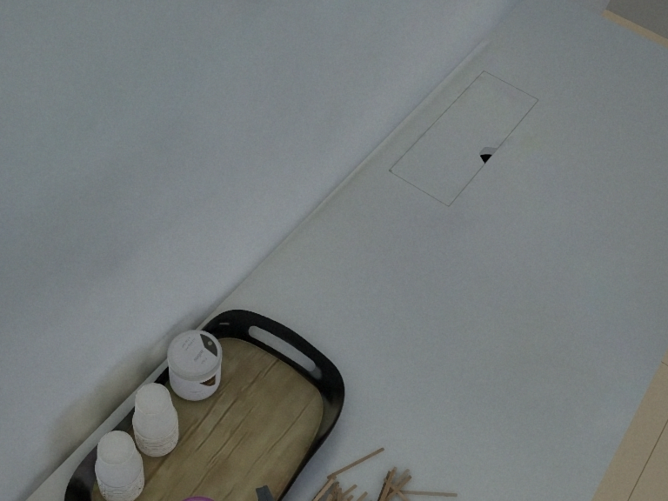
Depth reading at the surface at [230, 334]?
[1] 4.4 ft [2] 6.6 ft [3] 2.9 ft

1

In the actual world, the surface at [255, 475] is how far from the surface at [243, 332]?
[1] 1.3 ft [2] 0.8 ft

2

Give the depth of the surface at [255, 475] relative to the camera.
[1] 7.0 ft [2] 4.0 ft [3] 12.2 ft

2

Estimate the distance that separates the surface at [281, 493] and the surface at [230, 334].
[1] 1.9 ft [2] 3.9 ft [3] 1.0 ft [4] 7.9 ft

3

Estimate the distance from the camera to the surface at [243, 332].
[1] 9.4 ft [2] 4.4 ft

2

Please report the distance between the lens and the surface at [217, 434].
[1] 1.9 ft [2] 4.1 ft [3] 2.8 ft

2

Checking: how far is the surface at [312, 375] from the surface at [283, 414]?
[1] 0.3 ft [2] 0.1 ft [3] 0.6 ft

1

